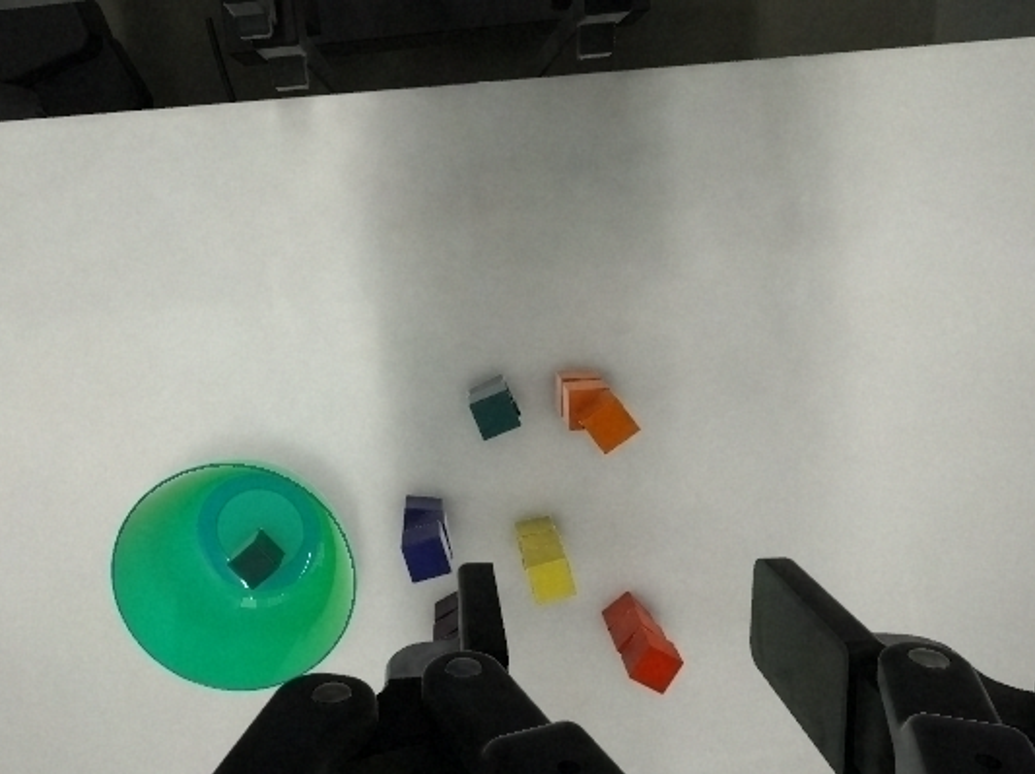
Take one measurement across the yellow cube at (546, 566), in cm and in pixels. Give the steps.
Real size ≈ 3.4 cm
Edges: (541, 547), (556, 599)
Size in pixels = sqrt((556 - 541)^2 + (599 - 547)^2) = 54 px
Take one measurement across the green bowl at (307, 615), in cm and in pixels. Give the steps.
Real size ≈ 14.9 cm
Edges: (120, 614), (347, 539)
Size in pixels = sqrt((347 - 120)^2 + (614 - 539)^2) = 239 px
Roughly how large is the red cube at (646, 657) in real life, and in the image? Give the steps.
Real size ≈ 3.5 cm
Edges: (626, 647), (677, 673)
Size in pixels = sqrt((677 - 626)^2 + (673 - 647)^2) = 57 px
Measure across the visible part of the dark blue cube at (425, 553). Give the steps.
Real size ≈ 3.2 cm
Edges: (418, 527), (433, 577)
Size in pixels = sqrt((433 - 418)^2 + (577 - 527)^2) = 52 px
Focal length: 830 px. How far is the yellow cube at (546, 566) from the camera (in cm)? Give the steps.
Depth = focal length * real size / size in pixels = 830 * 3.4 / 54 = 52.3 cm
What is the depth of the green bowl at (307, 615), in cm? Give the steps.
Depth = focal length * real size / size in pixels = 830 * 14.9 / 239 = 51.7 cm
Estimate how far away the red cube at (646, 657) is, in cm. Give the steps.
Depth = focal length * real size / size in pixels = 830 * 3.5 / 57 = 51.0 cm
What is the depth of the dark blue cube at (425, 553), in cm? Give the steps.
Depth = focal length * real size / size in pixels = 830 * 3.2 / 52 = 51.1 cm
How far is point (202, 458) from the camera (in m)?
0.580
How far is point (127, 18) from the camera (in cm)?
121.2
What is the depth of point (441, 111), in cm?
52.6
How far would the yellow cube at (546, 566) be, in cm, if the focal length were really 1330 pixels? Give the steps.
Depth = focal length * real size / size in pixels = 1330 * 3.4 / 54 = 83.7 cm
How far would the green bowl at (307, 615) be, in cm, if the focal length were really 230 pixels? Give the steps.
Depth = focal length * real size / size in pixels = 230 * 14.9 / 239 = 14.3 cm
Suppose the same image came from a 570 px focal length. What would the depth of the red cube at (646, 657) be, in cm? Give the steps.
Depth = focal length * real size / size in pixels = 570 * 3.5 / 57 = 35.0 cm
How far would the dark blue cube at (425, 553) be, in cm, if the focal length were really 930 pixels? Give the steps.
Depth = focal length * real size / size in pixels = 930 * 3.2 / 52 = 57.2 cm
